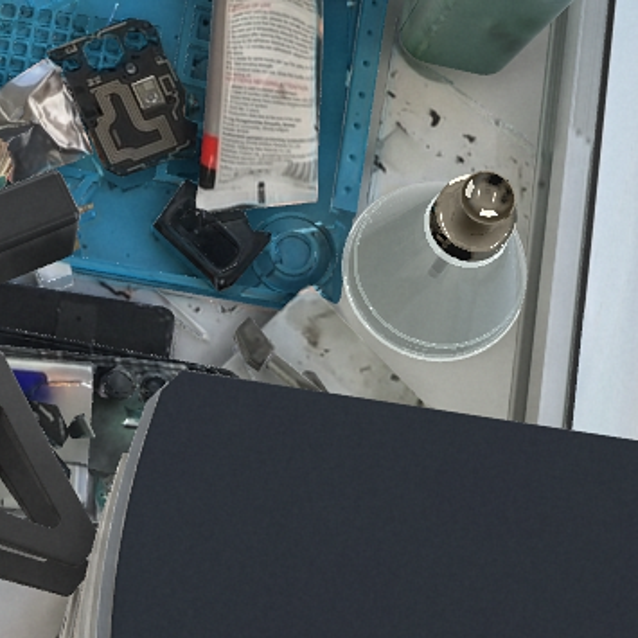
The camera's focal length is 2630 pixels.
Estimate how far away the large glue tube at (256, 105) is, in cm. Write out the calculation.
True size ~ 5.1 cm
Edges: (205, 103), (319, 108)
Size in the image = sqrt((319 - 205)**2 + (108 - 103)**2) = 114 px
Distance from the camera = focal length * true size / size in the image = 2630 * 5.1 / 114 = 117.7 cm
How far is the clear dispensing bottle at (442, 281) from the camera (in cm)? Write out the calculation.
True size ~ 8.1 cm
Edges: (354, 223), (510, 326)
Size in the image = sqrt((510 - 354)**2 + (326 - 223)**2) = 187 px
Distance from the camera = focal length * true size / size in the image = 2630 * 8.1 / 187 = 113.9 cm
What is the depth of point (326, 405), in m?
0.850
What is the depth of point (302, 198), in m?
1.141
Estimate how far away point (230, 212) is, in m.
1.134
